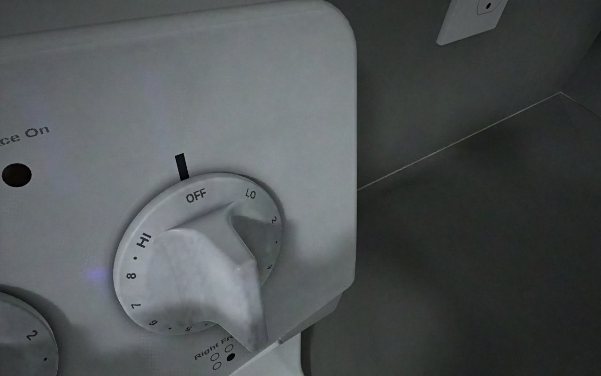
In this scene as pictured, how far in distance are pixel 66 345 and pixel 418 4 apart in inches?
11.79

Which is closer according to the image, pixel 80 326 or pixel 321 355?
pixel 80 326

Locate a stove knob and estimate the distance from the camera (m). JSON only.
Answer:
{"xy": [210, 236], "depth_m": 0.118}

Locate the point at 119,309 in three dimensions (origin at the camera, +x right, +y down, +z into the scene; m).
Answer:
(-0.053, 0.036, 0.130)

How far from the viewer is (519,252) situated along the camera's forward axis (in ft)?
1.399

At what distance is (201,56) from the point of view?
4.53 inches

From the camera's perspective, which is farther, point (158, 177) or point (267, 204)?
point (267, 204)

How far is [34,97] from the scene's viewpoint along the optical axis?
96mm

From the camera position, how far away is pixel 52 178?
105 millimetres

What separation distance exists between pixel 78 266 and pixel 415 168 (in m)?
0.420

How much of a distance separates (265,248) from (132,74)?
0.224 feet

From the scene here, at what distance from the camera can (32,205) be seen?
0.104 meters

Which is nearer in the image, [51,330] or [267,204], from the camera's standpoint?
[51,330]

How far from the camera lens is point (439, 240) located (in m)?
0.424

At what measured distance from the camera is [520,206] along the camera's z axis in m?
0.470

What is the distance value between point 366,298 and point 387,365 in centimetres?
5.6

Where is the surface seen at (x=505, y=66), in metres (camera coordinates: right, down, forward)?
(0.219, -0.130, 0.472)

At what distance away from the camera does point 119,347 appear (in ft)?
0.446
